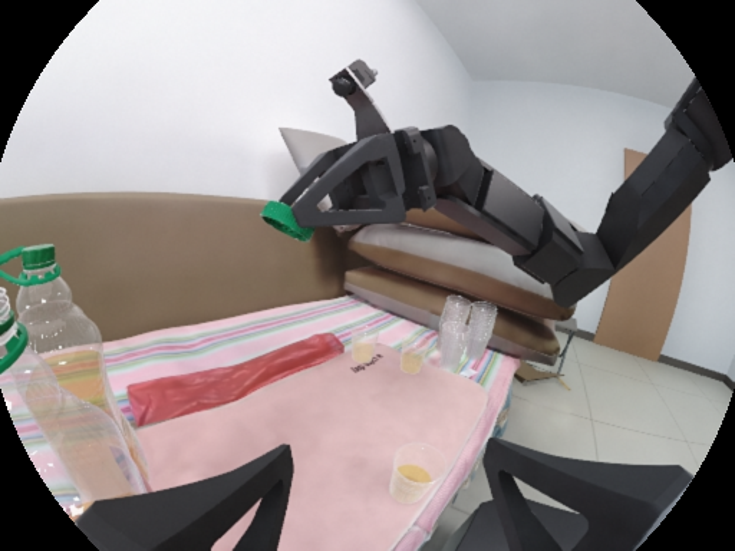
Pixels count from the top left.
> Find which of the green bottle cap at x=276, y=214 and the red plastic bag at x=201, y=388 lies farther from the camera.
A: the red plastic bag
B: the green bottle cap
A
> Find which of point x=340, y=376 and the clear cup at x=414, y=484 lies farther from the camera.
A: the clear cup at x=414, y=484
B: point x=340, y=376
B
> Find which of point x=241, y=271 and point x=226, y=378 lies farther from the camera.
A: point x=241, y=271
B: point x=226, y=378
A
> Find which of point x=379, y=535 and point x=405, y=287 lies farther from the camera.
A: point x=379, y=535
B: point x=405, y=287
B
